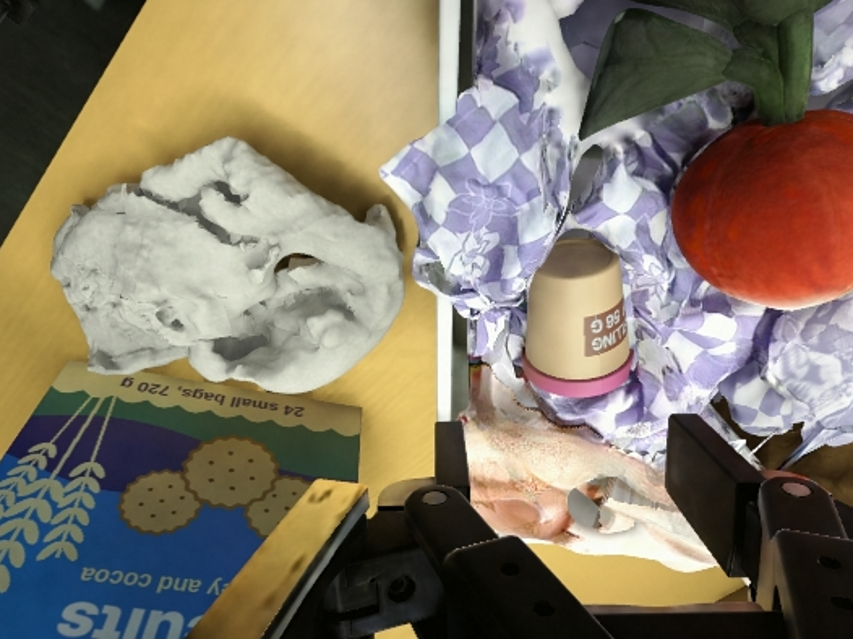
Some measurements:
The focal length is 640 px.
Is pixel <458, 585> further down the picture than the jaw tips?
Yes.
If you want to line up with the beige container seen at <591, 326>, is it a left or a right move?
right
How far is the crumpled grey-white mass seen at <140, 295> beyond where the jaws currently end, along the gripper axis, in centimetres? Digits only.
20.6
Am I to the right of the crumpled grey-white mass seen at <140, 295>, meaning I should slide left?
Yes.
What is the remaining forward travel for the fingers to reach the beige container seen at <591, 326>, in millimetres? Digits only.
101
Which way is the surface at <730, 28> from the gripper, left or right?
right
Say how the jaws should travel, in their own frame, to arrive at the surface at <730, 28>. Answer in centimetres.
right by 6.3, up by 11.6, forward by 7.1
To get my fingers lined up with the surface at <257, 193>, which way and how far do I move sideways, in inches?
left by 5.2
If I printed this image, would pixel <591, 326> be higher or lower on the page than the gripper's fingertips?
Higher.
